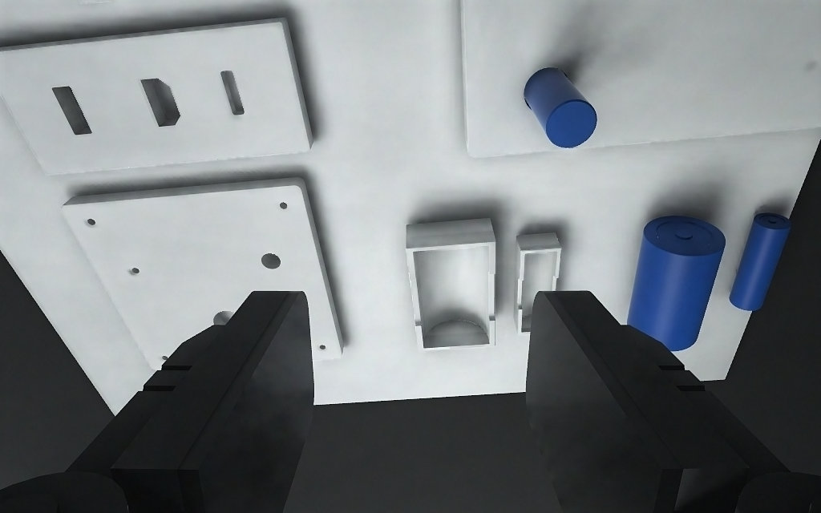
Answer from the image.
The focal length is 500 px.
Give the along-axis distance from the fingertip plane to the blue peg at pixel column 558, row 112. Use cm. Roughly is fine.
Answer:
around 10 centimeters
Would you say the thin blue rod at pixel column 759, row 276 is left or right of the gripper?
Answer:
right
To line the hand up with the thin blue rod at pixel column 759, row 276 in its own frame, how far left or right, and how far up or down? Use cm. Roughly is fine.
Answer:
17 centimeters right; 5 centimeters down
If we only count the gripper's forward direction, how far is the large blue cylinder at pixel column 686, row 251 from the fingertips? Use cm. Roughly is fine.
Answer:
around 14 centimeters
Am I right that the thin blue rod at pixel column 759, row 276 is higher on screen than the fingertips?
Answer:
yes
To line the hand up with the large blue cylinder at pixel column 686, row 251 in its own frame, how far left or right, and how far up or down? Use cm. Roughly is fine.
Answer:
12 centimeters right; 3 centimeters down
